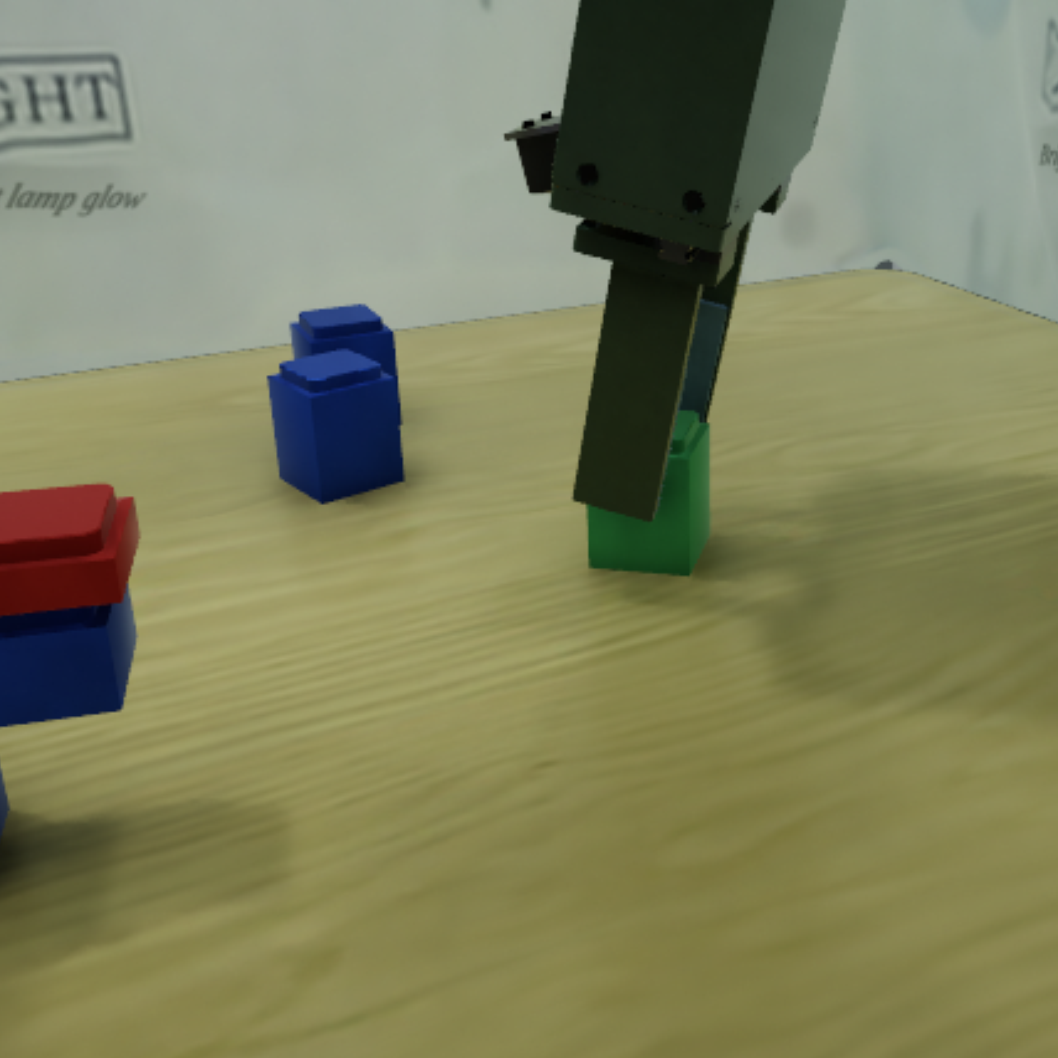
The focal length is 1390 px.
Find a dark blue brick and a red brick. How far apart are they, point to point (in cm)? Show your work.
Dark blue brick: pixel (337, 426), depth ≈ 47.1 cm
Red brick: pixel (43, 557), depth ≈ 26.7 cm
Difference across the image ≈ 3.0 cm
Depth difference = 47.1 − 26.7 = 20.4 cm
Straight-line distance = √(difference across the image² + depth difference²) = √(3.0² + 20.4²) = 20.6 cm
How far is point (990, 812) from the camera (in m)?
0.31
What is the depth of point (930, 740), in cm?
34.1
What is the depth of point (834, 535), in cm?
45.4
